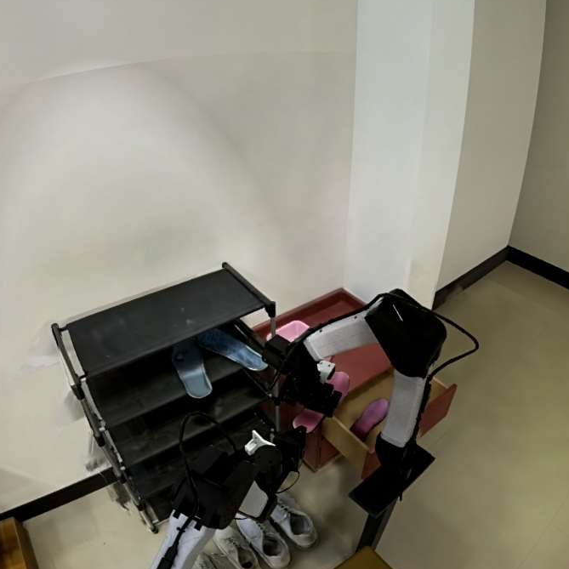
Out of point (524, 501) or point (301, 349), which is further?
point (524, 501)

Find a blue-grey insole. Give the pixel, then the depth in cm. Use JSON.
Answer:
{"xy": [188, 372], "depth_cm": 112.1}

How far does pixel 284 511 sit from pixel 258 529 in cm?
10.7

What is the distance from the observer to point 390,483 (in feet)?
2.612

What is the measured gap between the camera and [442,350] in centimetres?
201.0

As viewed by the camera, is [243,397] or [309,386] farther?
[243,397]

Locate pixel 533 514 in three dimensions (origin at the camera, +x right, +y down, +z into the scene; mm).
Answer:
(920, 868, 1192)

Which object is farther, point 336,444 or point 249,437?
point 249,437

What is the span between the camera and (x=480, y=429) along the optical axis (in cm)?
157.2

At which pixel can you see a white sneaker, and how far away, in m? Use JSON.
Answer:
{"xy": [282, 560], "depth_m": 1.089}

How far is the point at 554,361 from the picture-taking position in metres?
1.888

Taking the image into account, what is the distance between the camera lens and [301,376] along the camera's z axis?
836mm

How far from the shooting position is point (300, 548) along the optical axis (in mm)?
1176

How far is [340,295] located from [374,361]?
14.11 inches

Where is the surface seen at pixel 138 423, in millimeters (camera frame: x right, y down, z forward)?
(-450, 430, 1180)

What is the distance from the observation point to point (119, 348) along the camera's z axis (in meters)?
0.939

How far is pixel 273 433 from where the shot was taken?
1.397 metres

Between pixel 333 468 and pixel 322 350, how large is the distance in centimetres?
91.6

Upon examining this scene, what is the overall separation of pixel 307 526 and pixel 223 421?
0.482 metres
